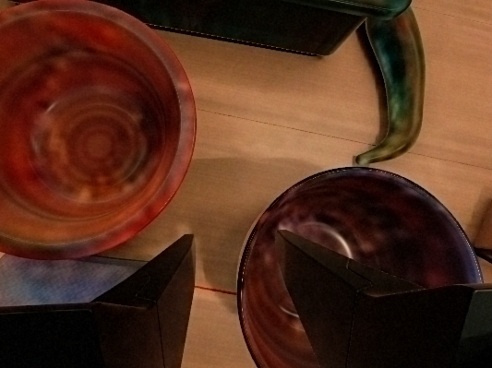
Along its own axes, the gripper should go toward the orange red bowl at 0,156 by 6 inches left and 1 inch up.
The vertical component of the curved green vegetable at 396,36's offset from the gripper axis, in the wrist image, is 5 inches up.
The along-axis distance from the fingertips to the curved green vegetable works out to 5 inches.
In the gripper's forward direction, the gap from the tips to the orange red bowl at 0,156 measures 3 inches.
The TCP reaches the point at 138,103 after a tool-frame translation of 3 inches left, 2 inches up and 5 inches forward.
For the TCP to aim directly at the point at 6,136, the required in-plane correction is 6 inches left and 1 inch up.
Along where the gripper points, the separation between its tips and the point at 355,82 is 6 inches.
